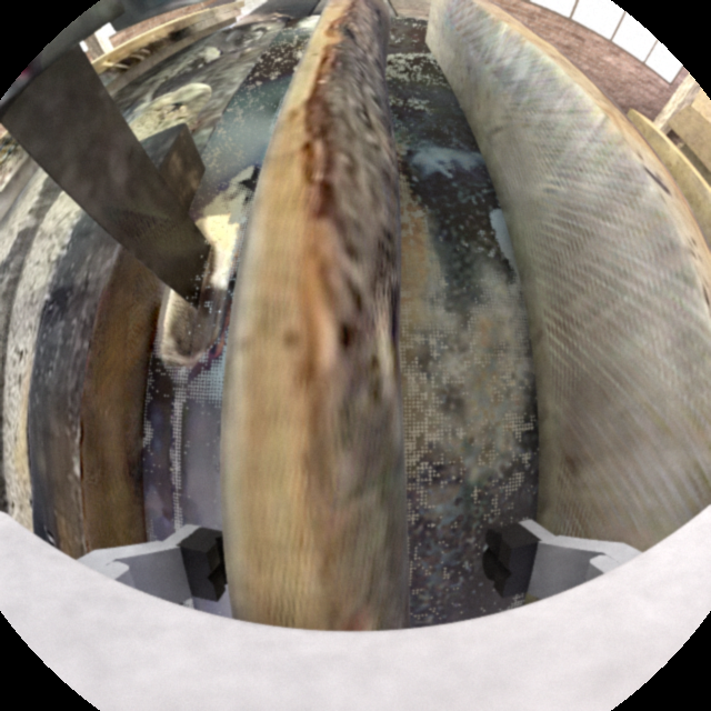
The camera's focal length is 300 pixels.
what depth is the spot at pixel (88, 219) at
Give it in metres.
Depth: 0.136 metres.
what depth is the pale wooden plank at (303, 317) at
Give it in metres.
Depth: 0.056 metres.
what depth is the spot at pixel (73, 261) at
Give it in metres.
Depth: 0.129 metres.
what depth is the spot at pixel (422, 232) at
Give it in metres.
Depth: 0.183 metres.
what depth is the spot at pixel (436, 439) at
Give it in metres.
Depth: 0.153 metres.
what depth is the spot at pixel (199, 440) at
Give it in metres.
Depth: 0.152 metres.
